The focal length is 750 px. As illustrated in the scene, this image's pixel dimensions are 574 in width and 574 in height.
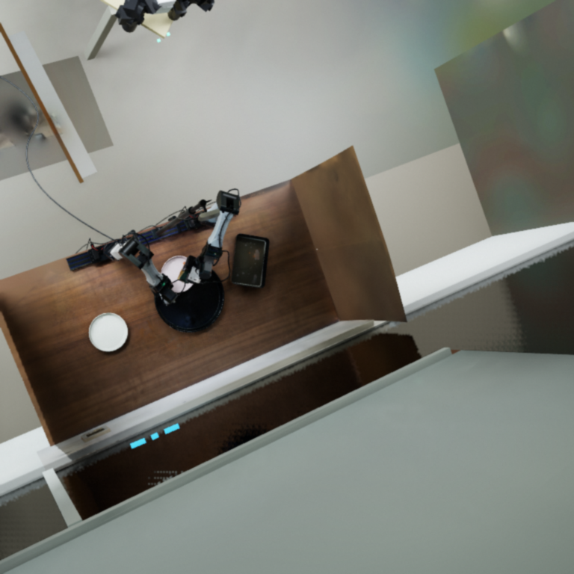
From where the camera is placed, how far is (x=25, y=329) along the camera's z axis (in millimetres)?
3496

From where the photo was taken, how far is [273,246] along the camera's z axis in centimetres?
399.3

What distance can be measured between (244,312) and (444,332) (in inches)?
46.07

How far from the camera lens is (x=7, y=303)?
347.3cm

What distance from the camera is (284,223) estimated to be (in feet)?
13.206

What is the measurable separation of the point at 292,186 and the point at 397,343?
121.1cm

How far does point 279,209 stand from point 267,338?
68.6 cm

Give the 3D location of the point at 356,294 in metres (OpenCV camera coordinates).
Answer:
(0.358, 0.040, 3.867)

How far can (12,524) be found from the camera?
2.588m

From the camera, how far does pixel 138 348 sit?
369.3cm

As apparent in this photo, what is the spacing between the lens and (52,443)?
11.536 feet

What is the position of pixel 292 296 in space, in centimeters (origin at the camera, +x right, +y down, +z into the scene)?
(3.0, 5.0, 402.1)

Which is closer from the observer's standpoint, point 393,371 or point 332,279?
point 393,371

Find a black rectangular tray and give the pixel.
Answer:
(247, 261)

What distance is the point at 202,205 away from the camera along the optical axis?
2919mm

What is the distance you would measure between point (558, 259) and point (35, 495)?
269.6 cm

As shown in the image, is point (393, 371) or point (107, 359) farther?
point (107, 359)

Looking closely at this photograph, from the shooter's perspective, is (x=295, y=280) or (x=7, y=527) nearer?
(x=7, y=527)
